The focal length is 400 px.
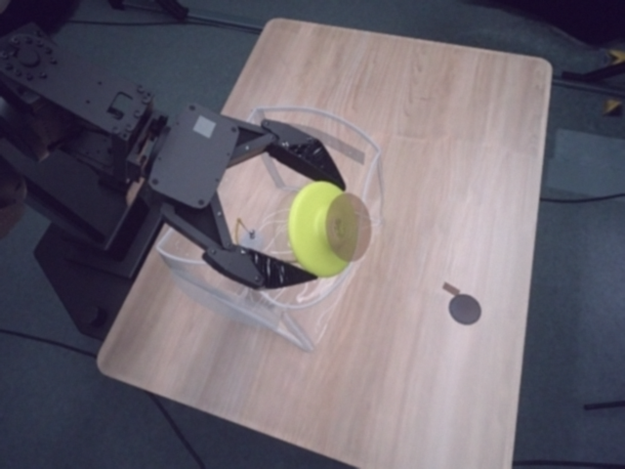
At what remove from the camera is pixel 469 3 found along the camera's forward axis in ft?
6.095

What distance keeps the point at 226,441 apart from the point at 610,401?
1113 mm

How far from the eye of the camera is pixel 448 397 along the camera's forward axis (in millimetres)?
552

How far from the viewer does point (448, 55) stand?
817mm

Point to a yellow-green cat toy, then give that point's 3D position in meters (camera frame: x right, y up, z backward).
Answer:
[312, 213], at (0.000, 0.018, -0.346)

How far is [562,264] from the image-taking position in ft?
4.302

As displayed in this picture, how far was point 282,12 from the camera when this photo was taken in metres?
1.927

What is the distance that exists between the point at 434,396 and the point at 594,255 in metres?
1.089

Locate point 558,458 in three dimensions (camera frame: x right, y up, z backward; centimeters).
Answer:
(67.1, -61.3, -108.8)

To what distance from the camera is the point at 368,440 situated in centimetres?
53.7

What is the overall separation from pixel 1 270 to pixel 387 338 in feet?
4.978

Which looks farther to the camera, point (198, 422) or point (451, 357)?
point (198, 422)

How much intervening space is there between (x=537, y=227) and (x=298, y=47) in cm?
102.8

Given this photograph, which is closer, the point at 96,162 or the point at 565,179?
the point at 96,162

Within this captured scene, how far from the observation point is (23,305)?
139.0 centimetres

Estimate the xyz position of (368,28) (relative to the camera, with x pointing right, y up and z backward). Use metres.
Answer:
(0.259, 0.948, -1.836)

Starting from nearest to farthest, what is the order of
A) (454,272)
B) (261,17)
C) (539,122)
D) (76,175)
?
(454,272) < (539,122) < (76,175) < (261,17)

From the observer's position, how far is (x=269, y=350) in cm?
59.6
